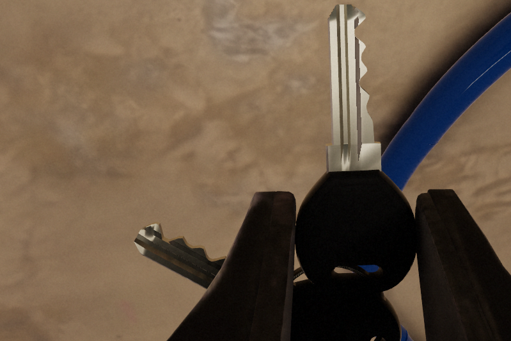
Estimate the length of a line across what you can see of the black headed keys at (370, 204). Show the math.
True span: about 2.0 cm
Endpoints: (302, 201), (410, 206)
Apparent span = sqrt((410 - 302)^2 + (206 - 201)^2) = 108 px
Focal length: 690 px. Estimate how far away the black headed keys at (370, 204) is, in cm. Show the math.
Depth = focal length * true span / apparent span = 690 * 2.0 / 108 = 12.8 cm
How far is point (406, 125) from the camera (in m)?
0.221
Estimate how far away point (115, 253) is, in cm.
28.3
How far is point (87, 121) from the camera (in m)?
0.233
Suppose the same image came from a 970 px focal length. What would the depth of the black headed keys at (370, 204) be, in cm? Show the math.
Depth = focal length * true span / apparent span = 970 * 2.0 / 108 = 18.0 cm
